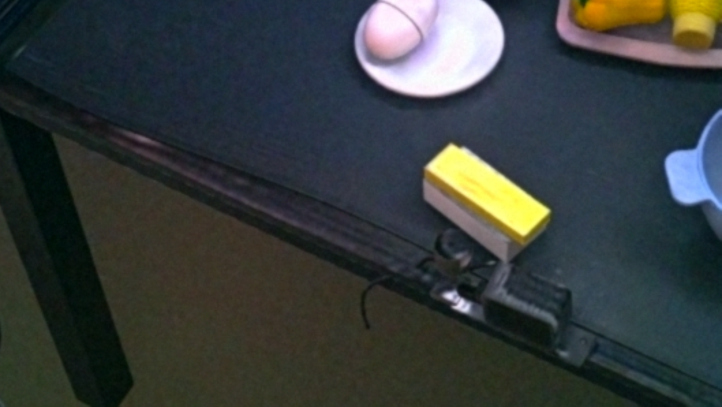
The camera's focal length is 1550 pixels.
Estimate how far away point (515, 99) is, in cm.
101.8
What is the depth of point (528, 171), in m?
0.981
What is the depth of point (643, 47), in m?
1.020
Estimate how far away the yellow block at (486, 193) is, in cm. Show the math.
Physical span ≈ 7.9 cm
Opposite edges: (435, 158), (539, 229)
Span in the image = √((539 - 435)² + (229 - 158)²) = 126 px
Depth = focal length · physical span / span in the image = 1550 · 7.9 / 126 = 97.2 cm
